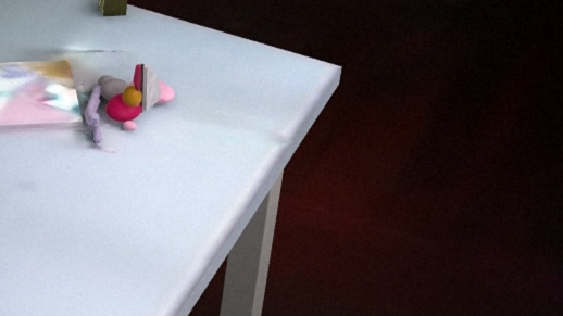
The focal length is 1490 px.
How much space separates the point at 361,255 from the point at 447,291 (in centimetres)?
17.2

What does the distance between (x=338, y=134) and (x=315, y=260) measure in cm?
43.5

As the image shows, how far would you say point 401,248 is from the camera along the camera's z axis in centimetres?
278.5

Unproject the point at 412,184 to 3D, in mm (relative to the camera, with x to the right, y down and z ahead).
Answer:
(260, 52, 2966)

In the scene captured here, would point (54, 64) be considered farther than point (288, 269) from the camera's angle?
No

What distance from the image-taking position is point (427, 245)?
2.80 meters

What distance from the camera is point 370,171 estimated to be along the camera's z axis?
117.51 inches

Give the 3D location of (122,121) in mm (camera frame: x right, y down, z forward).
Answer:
(-177, -41, 1655)

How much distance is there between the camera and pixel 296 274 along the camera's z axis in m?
2.68

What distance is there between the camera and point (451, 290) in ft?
8.86

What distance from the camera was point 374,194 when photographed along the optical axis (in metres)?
2.92

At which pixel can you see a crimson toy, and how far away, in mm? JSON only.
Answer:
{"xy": [139, 95], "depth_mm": 1653}

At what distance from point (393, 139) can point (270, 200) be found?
4.147 feet

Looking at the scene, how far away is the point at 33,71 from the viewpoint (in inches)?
67.87

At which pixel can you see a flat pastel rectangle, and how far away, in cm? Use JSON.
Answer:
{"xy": [38, 96], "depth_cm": 168.1}

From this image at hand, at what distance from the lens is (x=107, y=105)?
65.38 inches

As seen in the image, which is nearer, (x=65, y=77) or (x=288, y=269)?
(x=65, y=77)

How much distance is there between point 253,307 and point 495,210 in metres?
1.08
